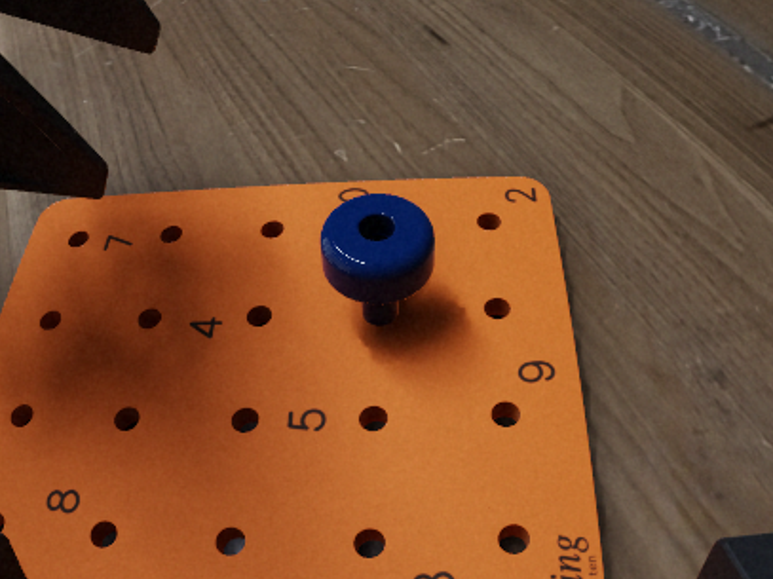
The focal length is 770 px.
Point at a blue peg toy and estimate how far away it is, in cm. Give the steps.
Pixel: (394, 268)
Endpoints: (338, 291), (420, 208)
Size in pixels = √((420 − 338)² + (291 − 208)²) = 117 px
True size ≈ 3.4 cm
Distance = focal length × true size ÷ size in pixels = 770 × 3.4 ÷ 117 = 22.4 cm
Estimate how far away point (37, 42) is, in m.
0.411
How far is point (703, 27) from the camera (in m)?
0.368
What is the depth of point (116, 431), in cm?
23.3
